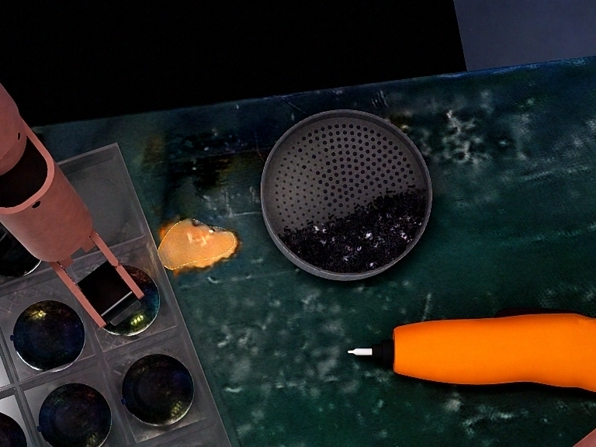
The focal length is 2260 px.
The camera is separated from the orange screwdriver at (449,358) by 1.42 metres.
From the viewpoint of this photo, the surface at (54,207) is 1.20 metres away.
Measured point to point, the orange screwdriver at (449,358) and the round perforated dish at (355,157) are 0.15 metres apart.
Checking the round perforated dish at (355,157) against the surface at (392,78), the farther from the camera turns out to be the surface at (392,78).
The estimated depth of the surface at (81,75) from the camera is 1.83 metres.
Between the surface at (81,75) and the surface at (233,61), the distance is 0.13 metres.
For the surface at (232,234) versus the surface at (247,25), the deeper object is the surface at (247,25).
